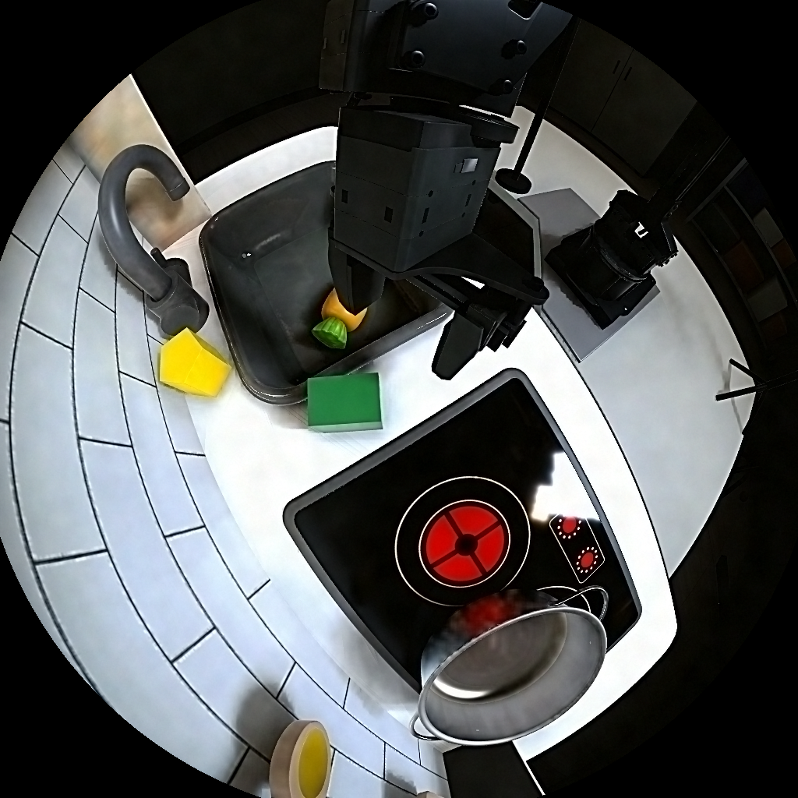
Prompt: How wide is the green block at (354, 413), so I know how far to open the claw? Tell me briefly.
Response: Best guess: 3.9cm.

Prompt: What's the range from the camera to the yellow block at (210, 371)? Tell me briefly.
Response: Around 16.8cm.

